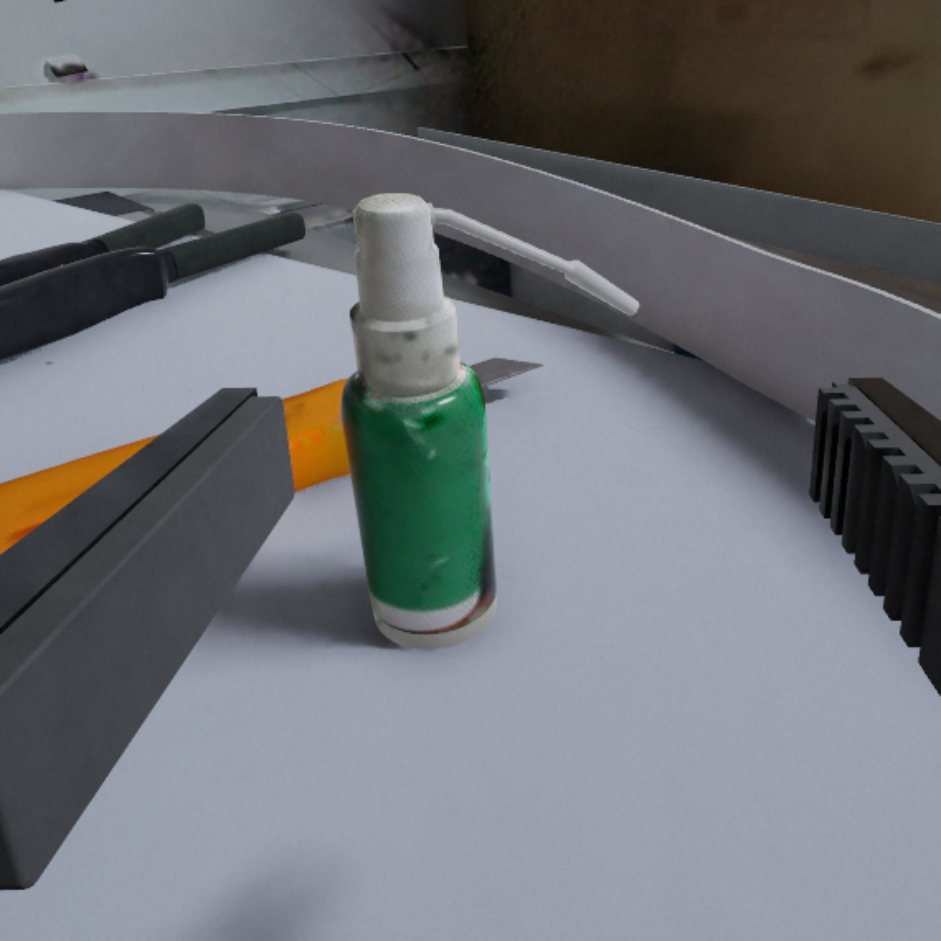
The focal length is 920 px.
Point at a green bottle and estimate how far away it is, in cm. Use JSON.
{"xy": [436, 509], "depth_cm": 19.4}
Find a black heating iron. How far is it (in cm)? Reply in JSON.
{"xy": [43, 296], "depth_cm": 37.6}
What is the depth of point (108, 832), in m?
0.171
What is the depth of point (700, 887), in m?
0.160
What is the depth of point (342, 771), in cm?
18.3
